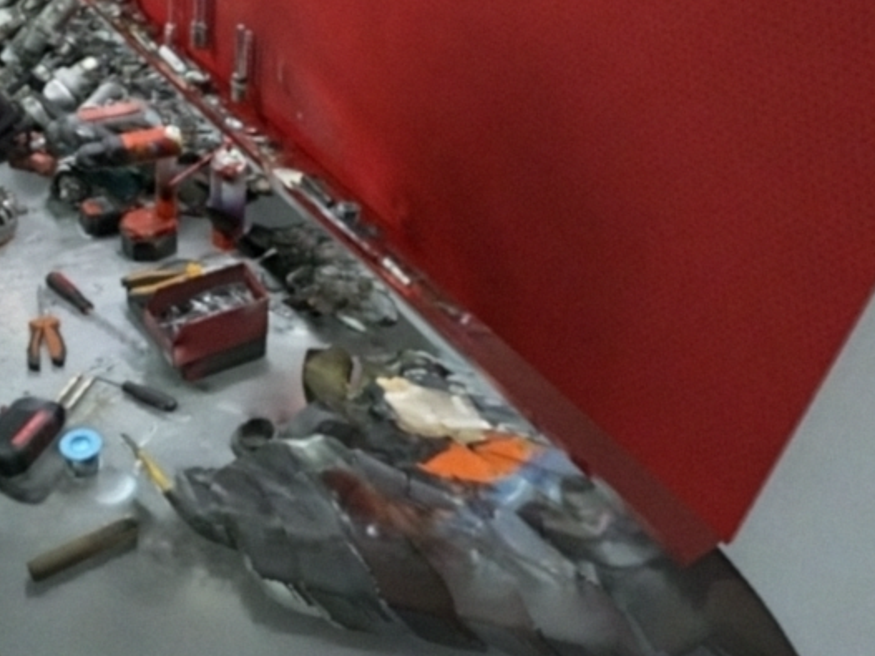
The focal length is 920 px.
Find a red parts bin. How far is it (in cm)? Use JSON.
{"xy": [251, 321], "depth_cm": 130.0}
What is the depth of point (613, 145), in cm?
99.0
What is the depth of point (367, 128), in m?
1.39
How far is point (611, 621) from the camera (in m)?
1.00
